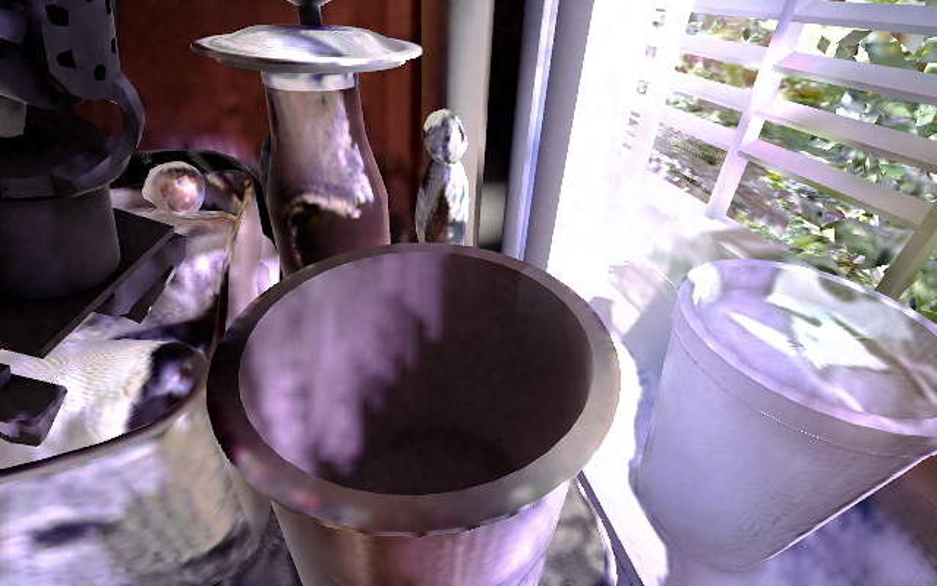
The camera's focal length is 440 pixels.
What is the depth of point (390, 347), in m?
0.316
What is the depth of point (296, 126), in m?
0.377
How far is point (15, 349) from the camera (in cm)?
18.7
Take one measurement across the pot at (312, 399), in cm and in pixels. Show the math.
Actual size ~ 16.0 cm
Edge pixels: (208, 413), (616, 413)
Apparent size = 616 - 208 = 408 px
